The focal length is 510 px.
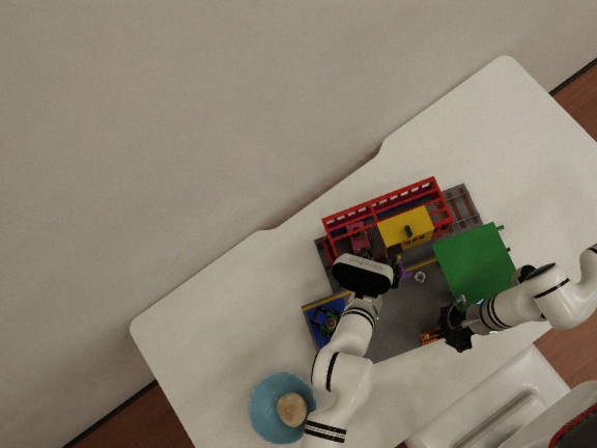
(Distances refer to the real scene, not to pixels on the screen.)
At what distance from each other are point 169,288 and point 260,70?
0.688 meters

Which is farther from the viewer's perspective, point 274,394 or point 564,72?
point 564,72

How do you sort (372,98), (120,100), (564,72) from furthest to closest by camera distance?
(564,72) > (372,98) > (120,100)

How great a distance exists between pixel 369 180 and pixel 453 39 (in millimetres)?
383

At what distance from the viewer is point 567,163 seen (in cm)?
120.8

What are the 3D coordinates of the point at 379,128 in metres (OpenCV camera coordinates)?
(0.198, -0.233, 1.227)

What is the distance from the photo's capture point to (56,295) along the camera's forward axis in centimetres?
96.1

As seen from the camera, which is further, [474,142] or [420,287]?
[474,142]

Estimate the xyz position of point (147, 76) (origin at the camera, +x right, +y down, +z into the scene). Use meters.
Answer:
(-0.187, -0.184, 0.643)

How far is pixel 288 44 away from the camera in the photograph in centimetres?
75.4

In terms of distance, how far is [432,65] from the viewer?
1.115m

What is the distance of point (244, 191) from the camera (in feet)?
3.511

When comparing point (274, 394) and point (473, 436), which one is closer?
point (274, 394)

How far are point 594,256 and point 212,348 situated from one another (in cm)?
86.4

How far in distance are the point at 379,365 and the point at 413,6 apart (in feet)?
2.493

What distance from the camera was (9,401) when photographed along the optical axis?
1.254 metres

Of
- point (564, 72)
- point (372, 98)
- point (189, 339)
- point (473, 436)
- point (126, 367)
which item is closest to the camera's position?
point (372, 98)

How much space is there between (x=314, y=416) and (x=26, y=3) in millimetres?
584

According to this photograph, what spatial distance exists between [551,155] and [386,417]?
0.742 meters

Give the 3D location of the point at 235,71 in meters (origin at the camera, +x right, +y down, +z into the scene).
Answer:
(-0.089, -0.219, 0.734)

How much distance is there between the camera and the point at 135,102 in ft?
2.192

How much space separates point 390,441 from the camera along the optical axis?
1.120 m

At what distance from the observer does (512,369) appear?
1499 mm
